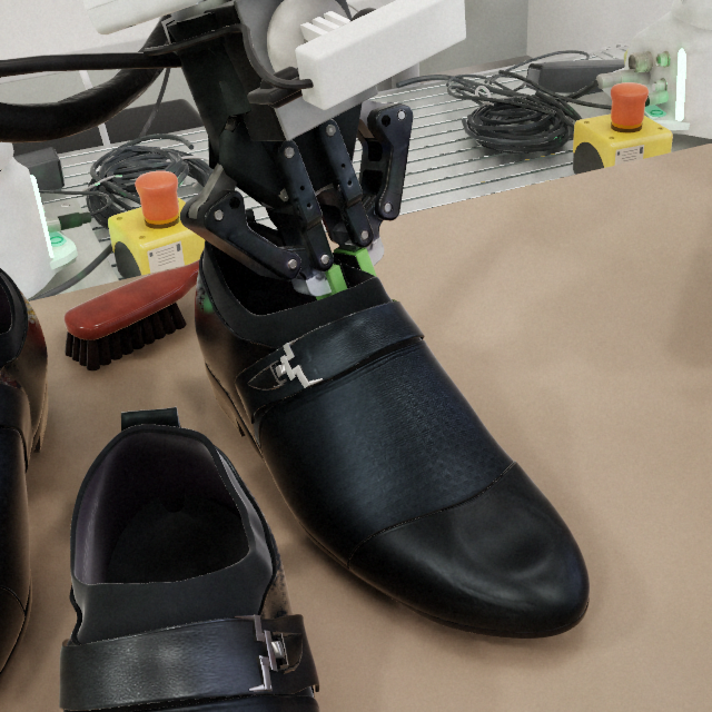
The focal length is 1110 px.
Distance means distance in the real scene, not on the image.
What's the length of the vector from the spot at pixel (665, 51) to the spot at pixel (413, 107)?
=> 32.6 cm
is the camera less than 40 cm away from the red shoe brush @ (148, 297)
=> No.
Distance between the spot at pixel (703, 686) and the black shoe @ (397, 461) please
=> It's about 15.4 cm.
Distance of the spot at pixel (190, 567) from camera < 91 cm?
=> Yes.
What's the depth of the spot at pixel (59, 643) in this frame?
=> I'd estimate 47.5 cm.
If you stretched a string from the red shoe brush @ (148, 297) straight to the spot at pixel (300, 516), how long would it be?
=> Approximately 21.6 cm.
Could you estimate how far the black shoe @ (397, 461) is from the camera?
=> Maybe 48.7 cm.
